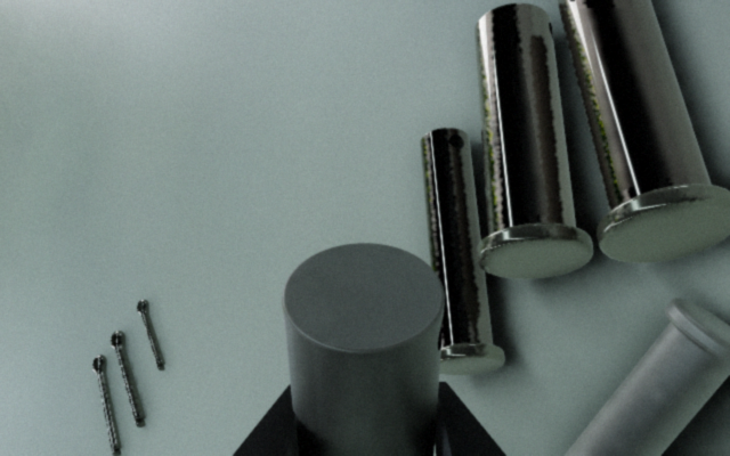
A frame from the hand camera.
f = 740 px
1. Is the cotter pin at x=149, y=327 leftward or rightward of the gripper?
left
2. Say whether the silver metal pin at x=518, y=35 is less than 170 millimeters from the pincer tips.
Yep.
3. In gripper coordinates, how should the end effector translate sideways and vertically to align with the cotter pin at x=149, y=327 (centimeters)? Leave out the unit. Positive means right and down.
[-9.1, 9.2]
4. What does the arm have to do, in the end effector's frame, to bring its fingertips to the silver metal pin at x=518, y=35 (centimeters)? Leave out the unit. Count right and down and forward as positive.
[3.7, -4.0, 8.8]
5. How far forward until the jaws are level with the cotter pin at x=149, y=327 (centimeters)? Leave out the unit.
18.0
